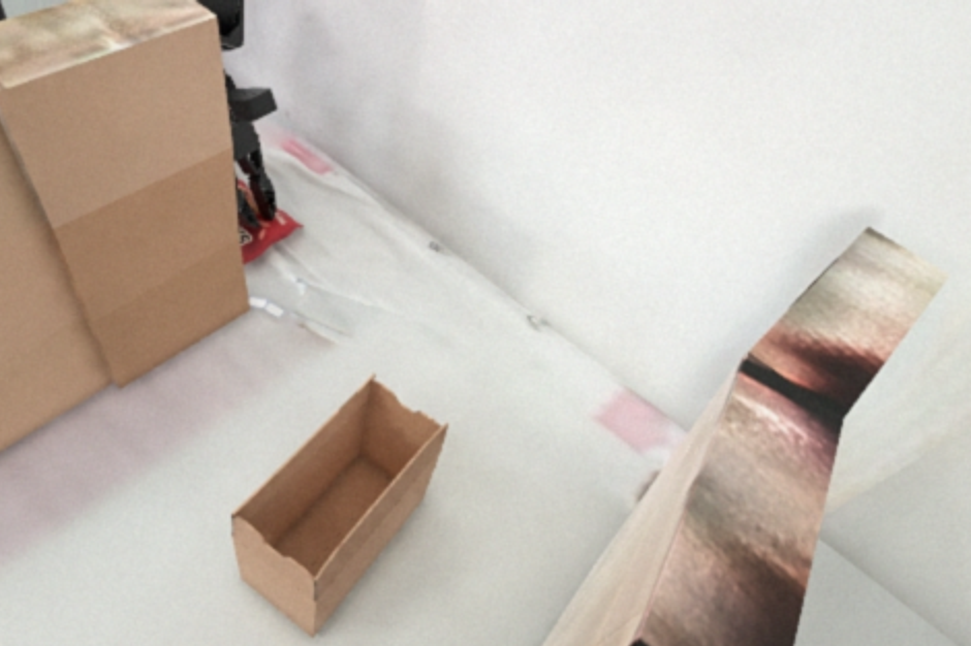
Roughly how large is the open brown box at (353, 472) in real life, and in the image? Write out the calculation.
Real size ≈ 25.3 cm
Edge pixels: (258, 593), (406, 407)
Size in pixels = √((406 - 258)² + (593 - 407)²) = 238 px
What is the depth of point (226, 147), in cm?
71.2
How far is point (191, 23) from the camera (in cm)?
59.1
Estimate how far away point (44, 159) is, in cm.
55.4
